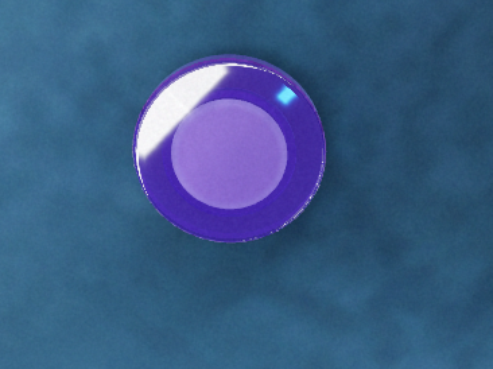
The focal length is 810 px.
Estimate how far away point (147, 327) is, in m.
0.144
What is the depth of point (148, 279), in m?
0.140
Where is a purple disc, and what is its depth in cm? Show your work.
Location: (213, 115)
Opposite edges: (161, 81), (297, 216)
Apparent size = sqrt((297 - 161)^2 + (216 - 81)^2) = 192 px
Real size ≈ 3.0 cm
Depth = focal length * real size / apparent size = 810 * 3.0 / 192 = 12.7 cm
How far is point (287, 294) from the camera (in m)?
0.141
